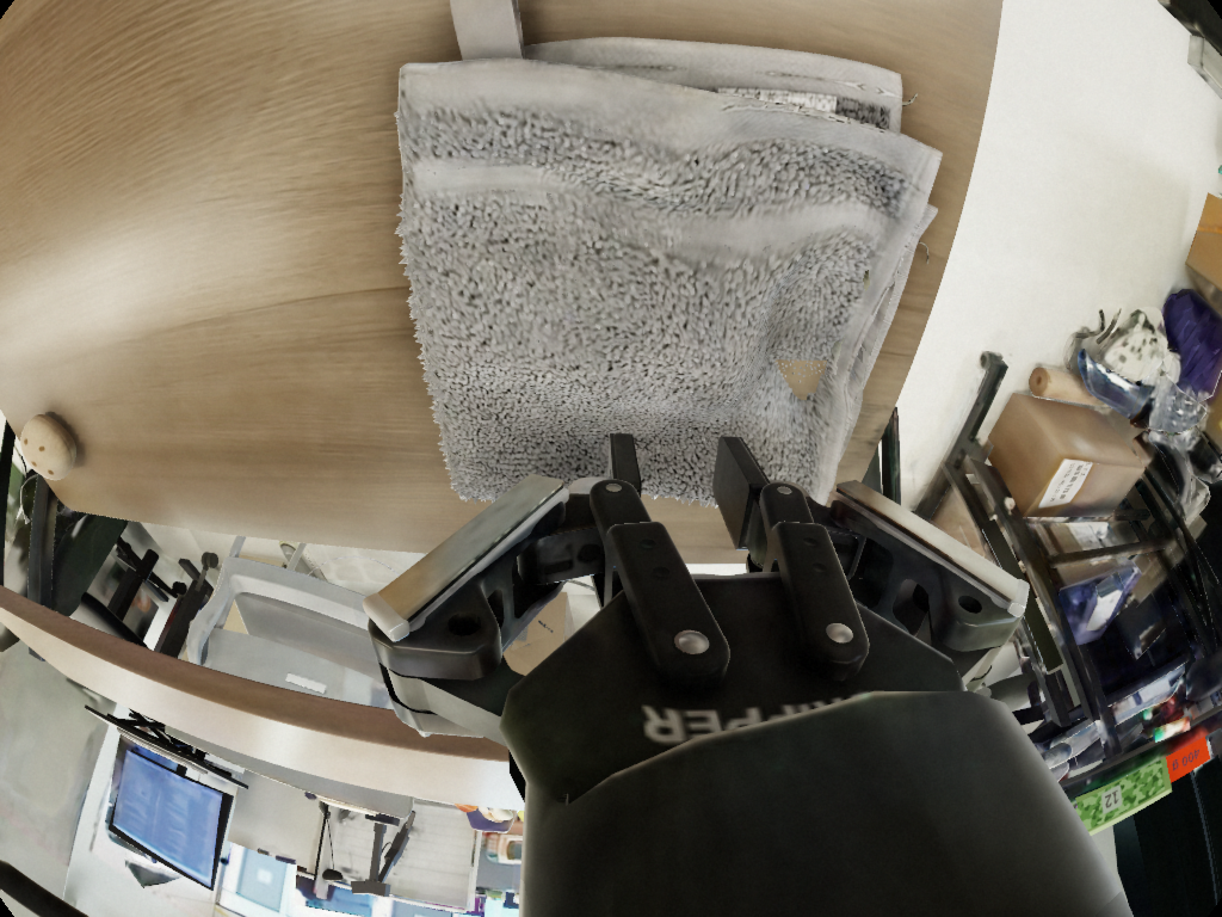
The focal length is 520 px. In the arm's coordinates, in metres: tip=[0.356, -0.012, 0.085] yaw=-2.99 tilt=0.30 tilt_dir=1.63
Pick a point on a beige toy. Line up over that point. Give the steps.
Beige toy: at (37, 437)
Spot straight below the gripper: (667, 412)
Gap right in the image ≈ -0.407 m
Gap up in the image ≈ -0.024 m
Image right, in the arm's axes = (cos(yaw), sin(yaw)) = (cos(-2.99), sin(-2.99)) = (-0.989, -0.151)
Image up, in the arm's axes = (-sin(yaw), cos(yaw)) = (0.151, -0.989)
Move = gap right × image right + gap up × image up = -0.407 × (-0.989, -0.151) + (-0.024) × (0.151, -0.989) = (0.399, 0.085) m
Target = tip + move = (0.356, -0.012) + (0.399, 0.085) = (0.755, 0.073) m
Distance to move = √(0.399² + 0.085²) = 0.408 m
Already lined up (within 0.02 m)? 0.408 ≥ 0.02, so no
